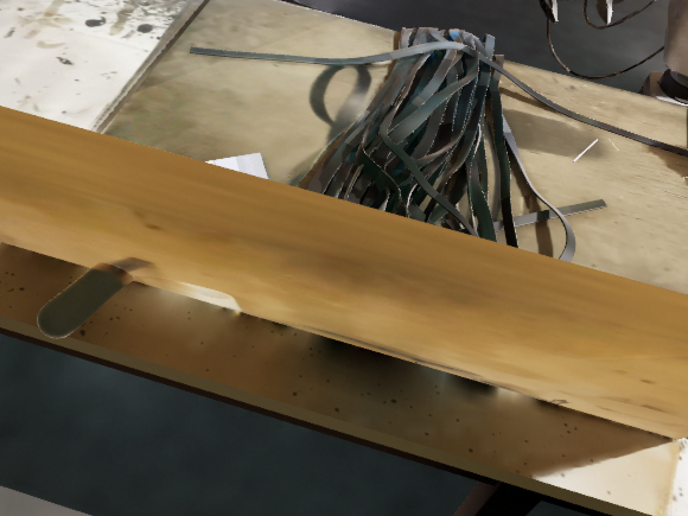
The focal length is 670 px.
In this photo, of the spot at pixel (21, 5) and the long black strap located at (571, 249), the one closer to the camera is the long black strap located at (571, 249).
Of the spot at pixel (1, 14) and the spot at pixel (446, 388), the camera is closer to the spot at pixel (446, 388).
Looking through the camera, the spot at pixel (445, 131) is about 106.0 cm away.
The photo places the spot at pixel (403, 137) at a depth of 101.0 cm.
